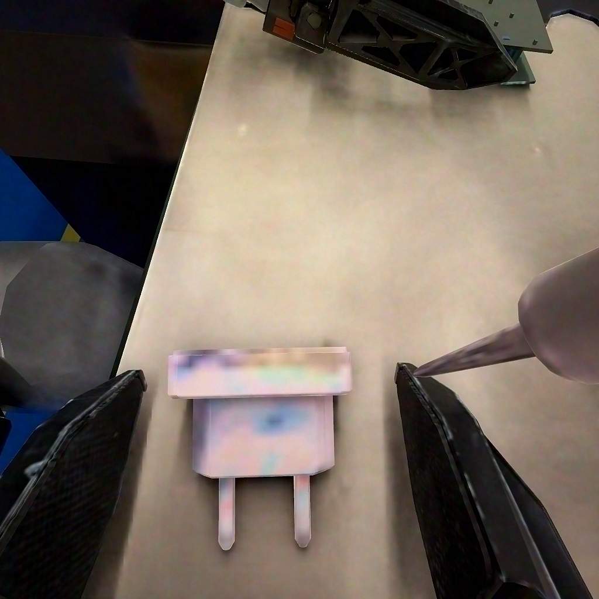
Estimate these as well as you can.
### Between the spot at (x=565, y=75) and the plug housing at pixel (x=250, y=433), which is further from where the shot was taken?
It's the spot at (x=565, y=75).

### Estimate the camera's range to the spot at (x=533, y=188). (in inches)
Roughly 5.8 in from the viewpoint.

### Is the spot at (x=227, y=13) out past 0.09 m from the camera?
Yes.

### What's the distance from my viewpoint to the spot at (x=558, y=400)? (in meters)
Looks like 0.109 m.

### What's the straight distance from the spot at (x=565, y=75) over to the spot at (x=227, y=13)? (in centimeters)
That's roughly 17.6 cm.

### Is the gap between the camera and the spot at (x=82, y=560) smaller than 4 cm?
No.

